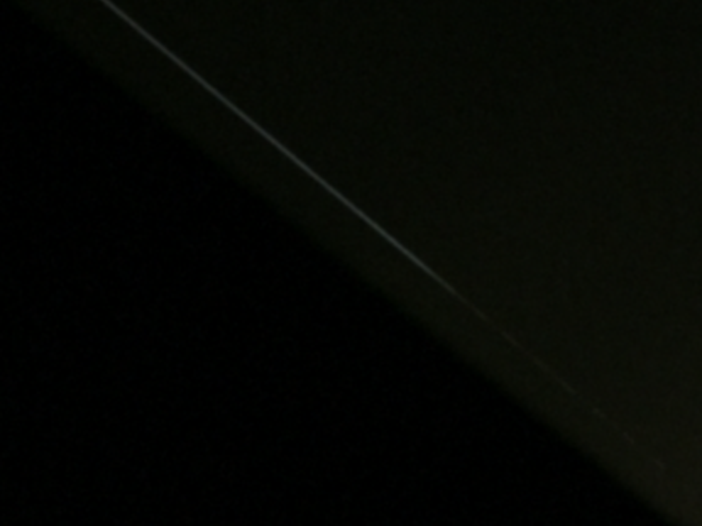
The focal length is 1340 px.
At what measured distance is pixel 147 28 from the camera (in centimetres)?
88.4

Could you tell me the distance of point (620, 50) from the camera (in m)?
1.038

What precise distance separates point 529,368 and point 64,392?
1.384 ft

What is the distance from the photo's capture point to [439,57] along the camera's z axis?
3.217 feet

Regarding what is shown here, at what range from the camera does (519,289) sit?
114.8cm

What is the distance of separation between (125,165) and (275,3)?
153mm

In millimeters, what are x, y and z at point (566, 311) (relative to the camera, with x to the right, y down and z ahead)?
(191, 43, 1185)

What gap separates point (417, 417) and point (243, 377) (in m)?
0.184

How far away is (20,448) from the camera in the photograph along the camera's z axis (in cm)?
104.6

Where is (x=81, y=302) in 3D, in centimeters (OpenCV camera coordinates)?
(-19.8, 2.9, 98.8)

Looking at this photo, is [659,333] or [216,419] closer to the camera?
[216,419]

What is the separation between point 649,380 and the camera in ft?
4.210

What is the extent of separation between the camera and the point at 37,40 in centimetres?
86.1

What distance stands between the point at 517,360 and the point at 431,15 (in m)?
0.369

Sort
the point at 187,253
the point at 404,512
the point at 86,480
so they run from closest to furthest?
the point at 187,253 → the point at 86,480 → the point at 404,512

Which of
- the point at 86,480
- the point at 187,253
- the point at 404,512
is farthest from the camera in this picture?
the point at 404,512

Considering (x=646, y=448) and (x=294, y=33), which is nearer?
(x=294, y=33)

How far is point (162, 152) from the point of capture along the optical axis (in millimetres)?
941

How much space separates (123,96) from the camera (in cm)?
90.5

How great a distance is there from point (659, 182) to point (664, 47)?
0.131m

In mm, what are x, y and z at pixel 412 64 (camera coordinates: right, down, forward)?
(45, -144, 976)

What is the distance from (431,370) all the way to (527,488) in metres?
0.218
